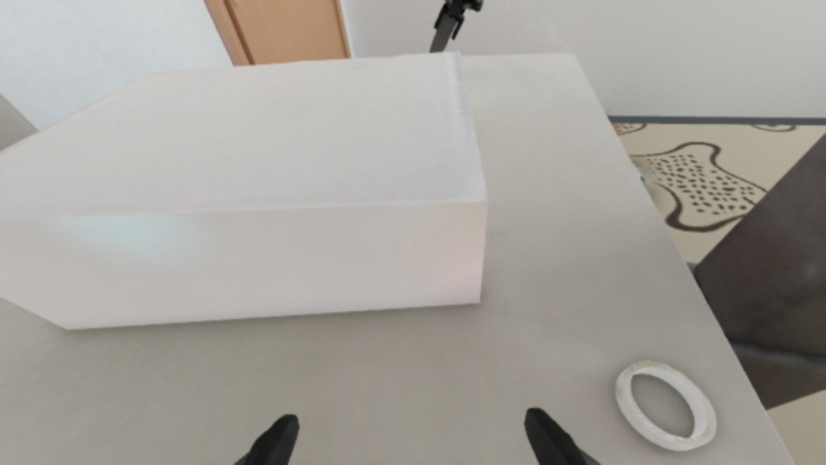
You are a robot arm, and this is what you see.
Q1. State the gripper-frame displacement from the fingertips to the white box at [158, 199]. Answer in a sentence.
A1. The fingertips need to go 14.2 cm to the left, 5.8 cm up and 9.0 cm forward.

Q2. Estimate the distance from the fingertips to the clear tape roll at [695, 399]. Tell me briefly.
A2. Close to 18.5 cm.

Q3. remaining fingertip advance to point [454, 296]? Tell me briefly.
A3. 12.4 cm along the approach axis.

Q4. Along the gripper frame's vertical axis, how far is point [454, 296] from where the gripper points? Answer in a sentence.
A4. The TCP, moving up or down in the gripper frame to center on point [454, 296], needs to go 2.9 cm down.

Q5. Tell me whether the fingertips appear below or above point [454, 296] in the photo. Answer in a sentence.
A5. In the photo, the fingertips are below point [454, 296].

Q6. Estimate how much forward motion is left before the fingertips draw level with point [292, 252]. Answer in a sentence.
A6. It's 9.1 cm.

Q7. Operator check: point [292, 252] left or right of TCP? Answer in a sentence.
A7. That's left.

